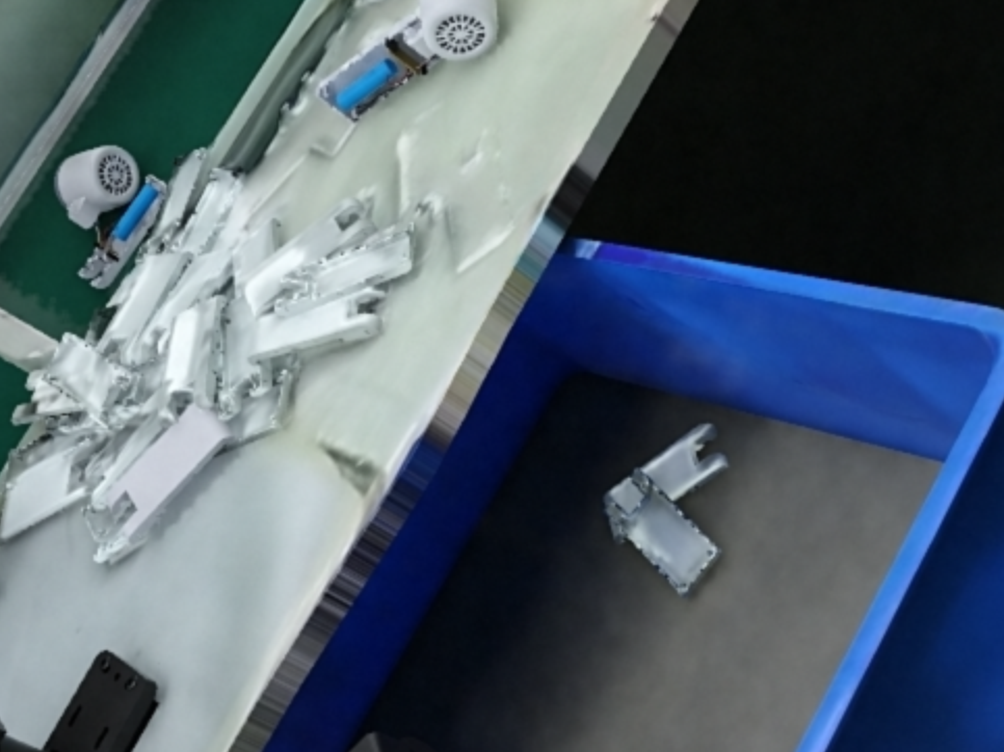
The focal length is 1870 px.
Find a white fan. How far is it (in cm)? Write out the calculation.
Pixel: (109, 185)
Endpoints: (64, 205), (129, 156)
Size in the image = √((129 − 64)² + (205 − 156)²) = 81 px
Physical size ≈ 7.0 cm
Distance from the camera = focal length × physical size / size in the image = 1870 × 7.0 / 81 = 161.6 cm
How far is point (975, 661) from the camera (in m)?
0.979
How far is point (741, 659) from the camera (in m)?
1.259
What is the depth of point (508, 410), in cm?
150.6
